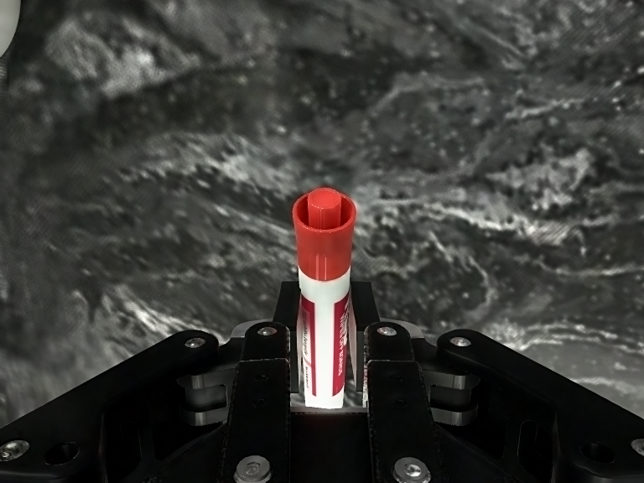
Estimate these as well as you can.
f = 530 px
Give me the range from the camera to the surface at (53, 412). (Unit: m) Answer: roughly 0.106 metres
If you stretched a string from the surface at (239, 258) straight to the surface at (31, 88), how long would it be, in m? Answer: roughly 0.149 metres
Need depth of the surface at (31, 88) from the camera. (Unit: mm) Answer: roughly 287 millimetres
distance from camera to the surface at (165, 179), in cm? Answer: roughly 27.1 centimetres
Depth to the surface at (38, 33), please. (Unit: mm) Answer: roughly 276 millimetres
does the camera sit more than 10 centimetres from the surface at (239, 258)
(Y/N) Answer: Y
